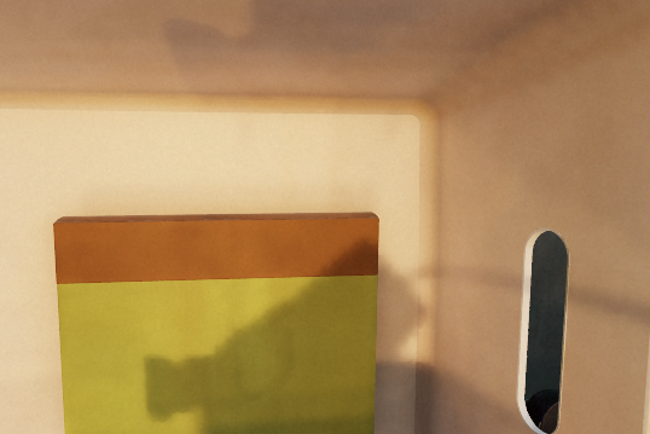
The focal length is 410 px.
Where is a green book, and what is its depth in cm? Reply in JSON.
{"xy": [189, 348], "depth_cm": 25.2}
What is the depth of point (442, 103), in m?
0.268
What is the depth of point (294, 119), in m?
0.280
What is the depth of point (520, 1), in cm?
15.9
